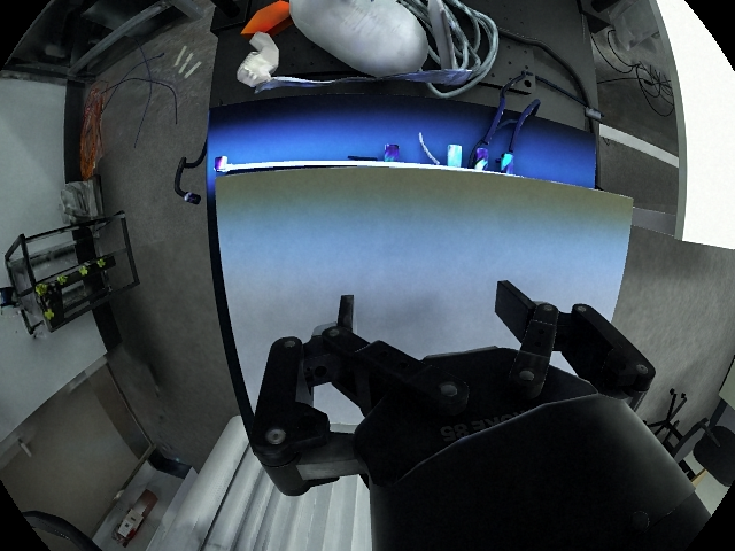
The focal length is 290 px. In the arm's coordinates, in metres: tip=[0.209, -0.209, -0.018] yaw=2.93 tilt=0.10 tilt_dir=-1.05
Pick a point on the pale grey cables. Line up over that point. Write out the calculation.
Pale grey cables: at (472, 14)
Where the gripper would land: (414, 269)
Offset right in the image ≈ 0.113 m
Offset up in the image ≈ 0.292 m
Image right, in the arm's axes = (cos(yaw), sin(yaw)) = (cos(2.93), sin(2.93)) = (-0.978, 0.210)
Image up, in the arm's axes = (-sin(yaw), cos(yaw)) = (-0.210, -0.978)
Move = offset right · image right + offset up · image up = 0.113 · (-0.978, 0.210) + 0.292 · (-0.210, -0.978) = (-0.172, -0.262) m
New position = tip + move = (0.209, -0.209) + (-0.172, -0.262) = (0.037, -0.471) m
Length of the move = √((-0.172)² + (-0.262)²) = 0.313 m
Lined up to begin with (within 0.02 m)? 0.313 ≥ 0.02, so no
